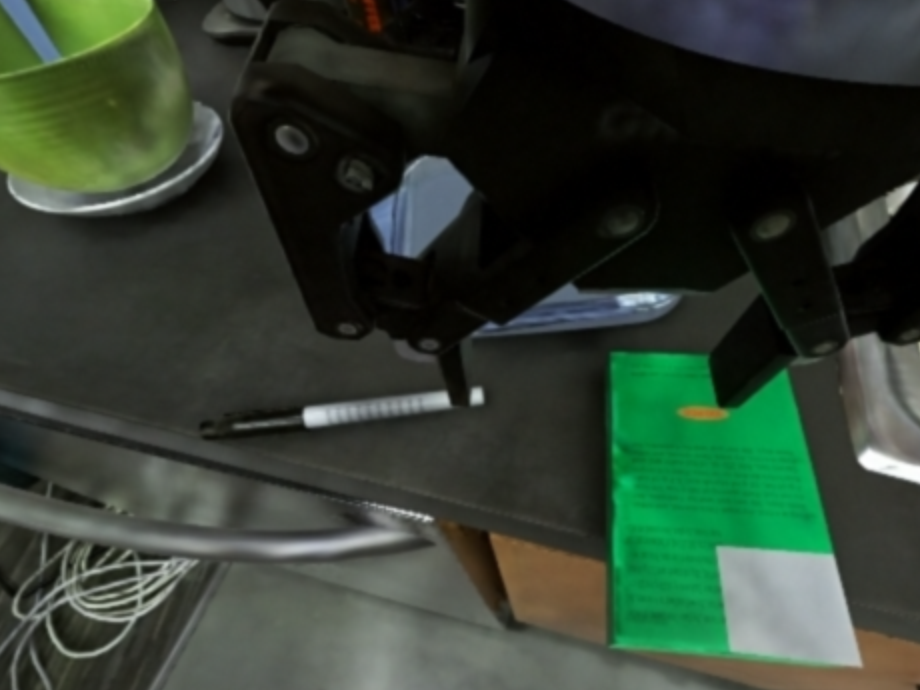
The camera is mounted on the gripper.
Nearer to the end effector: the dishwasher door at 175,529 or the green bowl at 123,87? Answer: The closer one is the dishwasher door.
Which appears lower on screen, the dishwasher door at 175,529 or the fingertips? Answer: The dishwasher door at 175,529 is lower in the shot.
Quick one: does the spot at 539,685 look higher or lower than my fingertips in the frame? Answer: The spot at 539,685 is lower in the frame.
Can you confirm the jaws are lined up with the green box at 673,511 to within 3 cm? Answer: no
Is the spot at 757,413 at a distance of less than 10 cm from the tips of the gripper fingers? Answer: yes
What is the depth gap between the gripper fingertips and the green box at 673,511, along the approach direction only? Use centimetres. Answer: The green box at 673,511: 2.5 cm.
